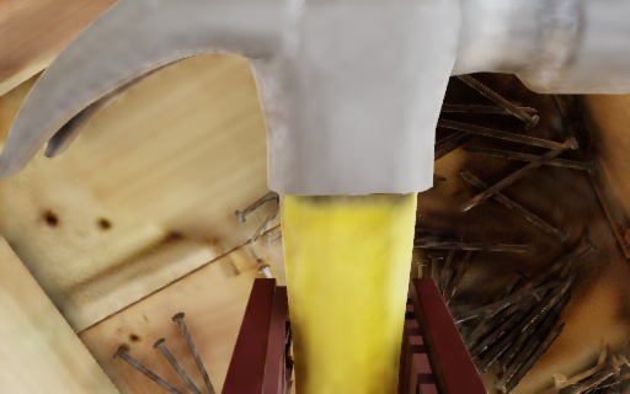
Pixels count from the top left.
Prompt: What's the distance to point (139, 321) from the camera position?
Response: Its depth is about 8.4 inches.

Prompt: Is point (521, 169) located more distant from the camera compared to point (298, 355)?
Response: yes

Prompt: Which one is less deep in the scene, point (129, 75) or the dark nail at (160, 345)?
Response: Point (129, 75) is closest.

Prompt: Please tell me the depth of point (389, 296) as seen from the camera.
Response: That's 3.1 inches.

